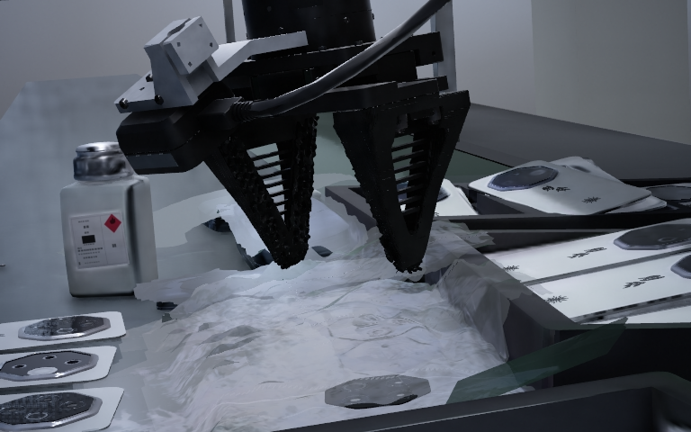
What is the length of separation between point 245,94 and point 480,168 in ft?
3.745

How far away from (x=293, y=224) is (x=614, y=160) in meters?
1.247

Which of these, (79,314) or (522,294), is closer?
(522,294)

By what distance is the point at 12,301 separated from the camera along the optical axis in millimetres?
950

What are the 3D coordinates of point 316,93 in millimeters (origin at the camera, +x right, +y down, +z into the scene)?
(-11, -47, 507)

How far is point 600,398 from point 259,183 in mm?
203

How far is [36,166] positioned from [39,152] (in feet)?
0.671

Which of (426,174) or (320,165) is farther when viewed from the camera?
(320,165)

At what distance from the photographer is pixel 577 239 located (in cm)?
88.7

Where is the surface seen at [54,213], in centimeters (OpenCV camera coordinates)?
(-30.2, -0.2, 138.2)

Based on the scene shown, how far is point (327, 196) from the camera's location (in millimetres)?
1146

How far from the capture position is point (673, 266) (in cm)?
76.5

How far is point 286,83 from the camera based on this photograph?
1.870ft

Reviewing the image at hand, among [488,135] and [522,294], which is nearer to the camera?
[522,294]

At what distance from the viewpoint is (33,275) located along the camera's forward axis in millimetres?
1044

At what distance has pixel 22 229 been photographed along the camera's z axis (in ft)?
4.238

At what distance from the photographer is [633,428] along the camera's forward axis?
0.511 metres
